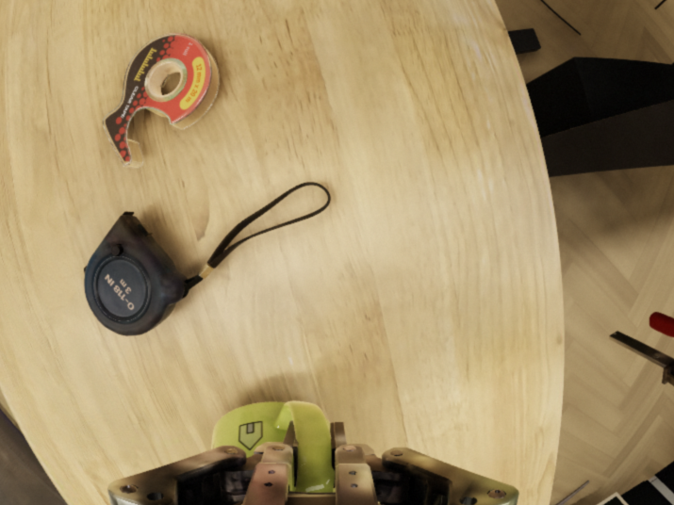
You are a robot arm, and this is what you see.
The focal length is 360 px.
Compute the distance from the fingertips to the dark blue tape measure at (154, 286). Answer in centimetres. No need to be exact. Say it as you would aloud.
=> Twelve centimetres
